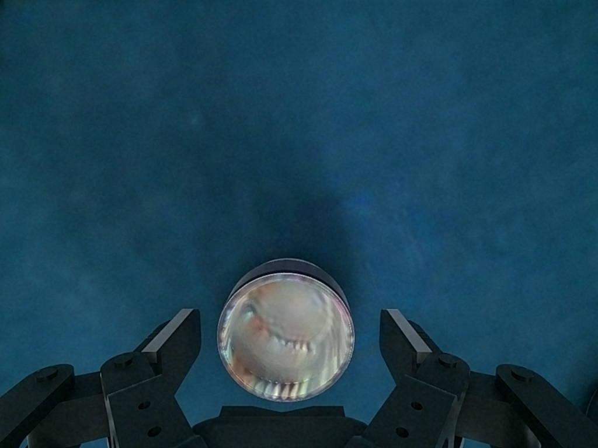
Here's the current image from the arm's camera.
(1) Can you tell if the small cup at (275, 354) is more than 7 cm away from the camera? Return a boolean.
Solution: true
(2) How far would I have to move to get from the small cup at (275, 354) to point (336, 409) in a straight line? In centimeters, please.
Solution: 8.9 cm
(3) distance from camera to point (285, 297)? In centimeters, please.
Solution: 15.6 cm
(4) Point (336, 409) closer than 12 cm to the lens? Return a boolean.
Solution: true
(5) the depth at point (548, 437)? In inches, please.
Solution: 2.5 in
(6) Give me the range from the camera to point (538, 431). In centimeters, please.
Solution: 6.6 cm
